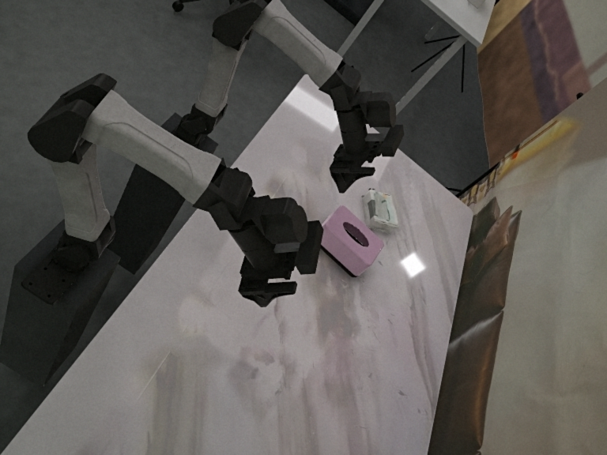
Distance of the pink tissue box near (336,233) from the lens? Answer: 133 centimetres
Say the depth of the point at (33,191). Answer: 186 centimetres
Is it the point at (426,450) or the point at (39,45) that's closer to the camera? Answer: The point at (426,450)
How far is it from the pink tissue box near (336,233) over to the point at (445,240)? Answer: 50 centimetres
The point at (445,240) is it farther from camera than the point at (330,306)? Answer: Yes
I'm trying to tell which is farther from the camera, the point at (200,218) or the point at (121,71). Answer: The point at (121,71)
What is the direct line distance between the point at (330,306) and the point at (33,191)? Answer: 122 centimetres
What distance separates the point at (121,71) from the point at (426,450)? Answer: 199 centimetres
